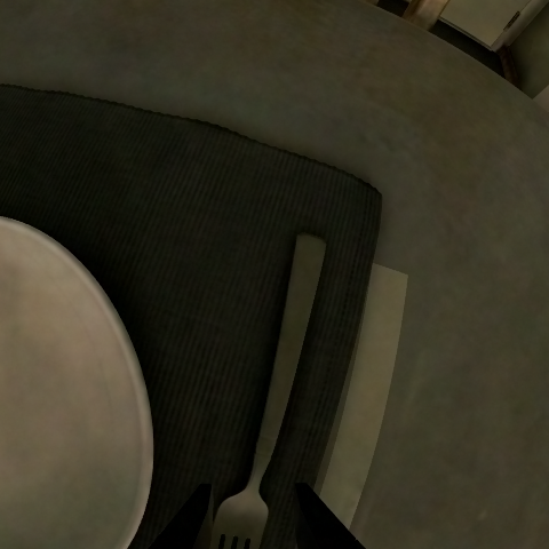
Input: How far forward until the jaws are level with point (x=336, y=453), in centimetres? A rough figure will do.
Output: 5
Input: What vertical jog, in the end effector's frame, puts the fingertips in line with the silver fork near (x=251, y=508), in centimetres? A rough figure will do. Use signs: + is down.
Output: +4
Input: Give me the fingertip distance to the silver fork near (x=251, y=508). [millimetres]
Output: 50
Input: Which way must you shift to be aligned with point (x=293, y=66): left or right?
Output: right
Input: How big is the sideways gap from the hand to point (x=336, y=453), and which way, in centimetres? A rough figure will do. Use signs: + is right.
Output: +4
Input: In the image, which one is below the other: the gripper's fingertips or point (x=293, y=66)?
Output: the gripper's fingertips
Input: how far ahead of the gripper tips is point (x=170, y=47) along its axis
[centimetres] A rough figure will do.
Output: 15
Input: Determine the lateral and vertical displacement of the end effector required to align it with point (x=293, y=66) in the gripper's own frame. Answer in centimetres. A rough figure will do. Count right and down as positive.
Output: [+3, -20]
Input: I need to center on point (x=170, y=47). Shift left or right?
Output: left
